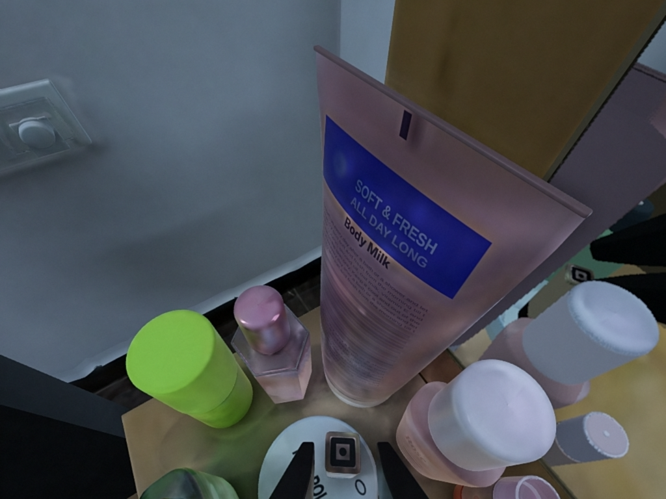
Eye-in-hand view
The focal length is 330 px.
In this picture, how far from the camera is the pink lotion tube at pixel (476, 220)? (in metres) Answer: 0.069 m or so.
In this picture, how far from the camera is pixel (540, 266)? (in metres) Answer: 0.096 m or so.
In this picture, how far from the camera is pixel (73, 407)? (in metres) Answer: 0.488 m or so.
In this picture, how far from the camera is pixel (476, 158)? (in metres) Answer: 0.063 m or so.
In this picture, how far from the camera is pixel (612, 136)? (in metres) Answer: 0.068 m or so.
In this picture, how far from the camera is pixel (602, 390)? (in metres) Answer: 0.096 m or so.
